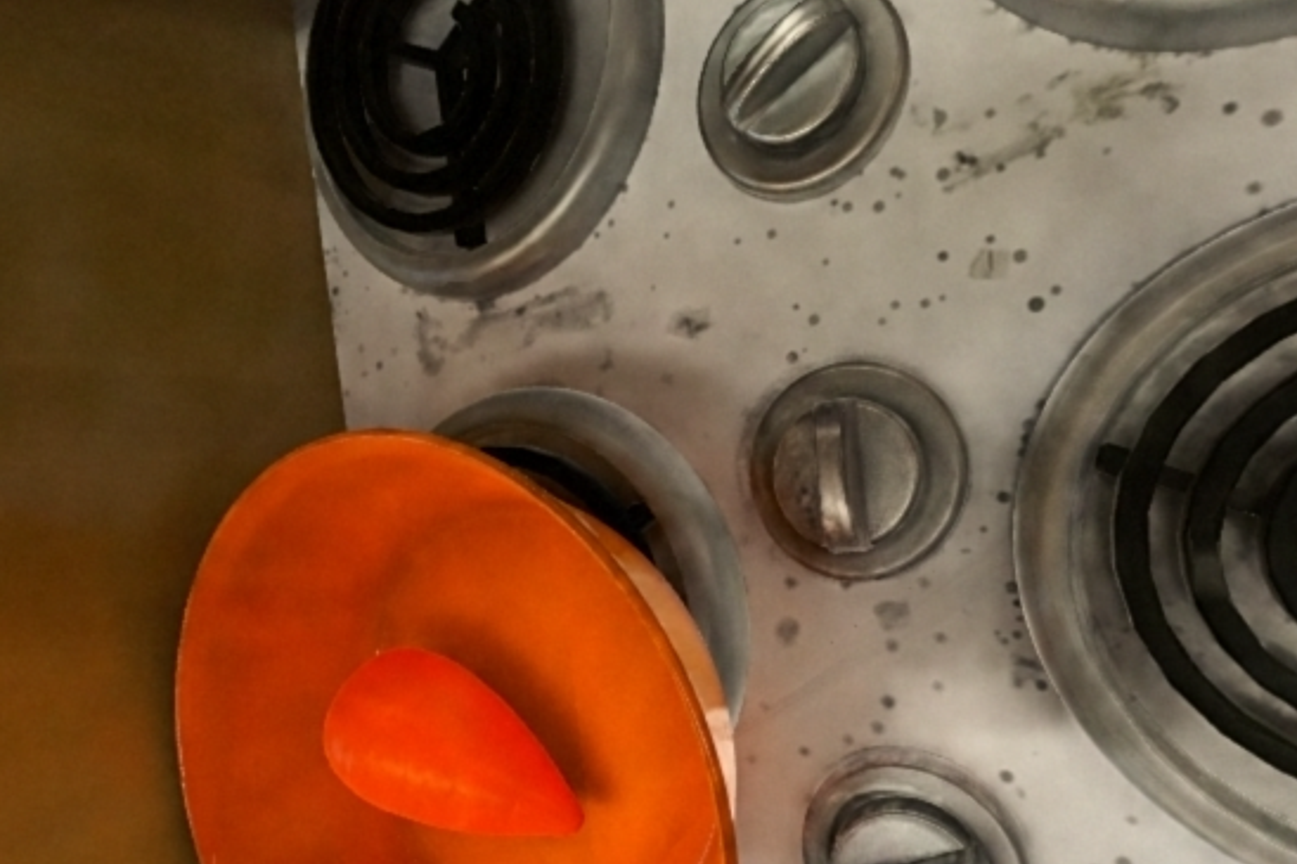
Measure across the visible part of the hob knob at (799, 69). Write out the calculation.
Physical size ≈ 3.5 cm
Opposite edges: (722, 69), (865, 69)
Apparent size = 865 − 722 = 143 px
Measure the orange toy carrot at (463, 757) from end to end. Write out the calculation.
Physical size ≈ 6.8 cm
Opposite edges: (336, 694), (584, 818)
Apparent size = √((584 − 336)² + (818 − 694)²) = 277 px
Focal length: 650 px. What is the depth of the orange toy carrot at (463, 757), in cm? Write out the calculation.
Distance = focal length × physical size / apparent size = 650 × 6.8 / 277 = 16.0 cm
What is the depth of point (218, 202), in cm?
20.3
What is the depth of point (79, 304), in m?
0.169
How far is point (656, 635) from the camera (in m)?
0.112
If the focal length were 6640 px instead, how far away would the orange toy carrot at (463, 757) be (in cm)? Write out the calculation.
Distance = focal length × physical size / apparent size = 6640 × 6.8 / 277 = 163.0 cm
